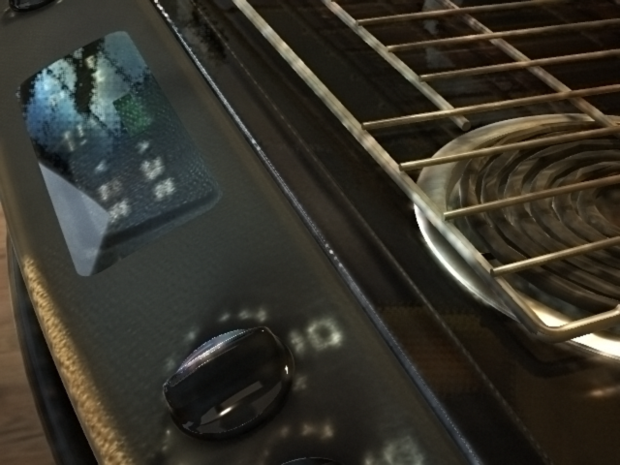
Am I right that pixel x=267, y=16 is closer to the camera than the range knob at x=214, y=395, or not? Yes or no?
=> no
Next, the distance between the range knob at x=214, y=395 and the wire rack at x=443, y=220. In cm, please.
=> 14.0 cm
Range to pixel x=232, y=154, in cm?
=> 54.7 cm
